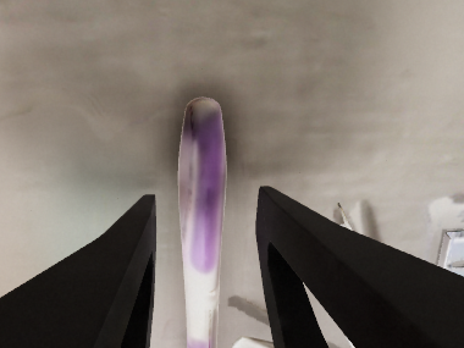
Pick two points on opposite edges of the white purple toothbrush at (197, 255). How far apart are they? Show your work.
Real span: about 1.1 cm
Opposite edges: (183, 255), (221, 255)
Apparent span = 221 - 183 = 38 px
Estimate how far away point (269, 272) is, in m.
0.096
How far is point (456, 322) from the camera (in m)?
0.042
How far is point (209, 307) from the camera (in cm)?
13.2
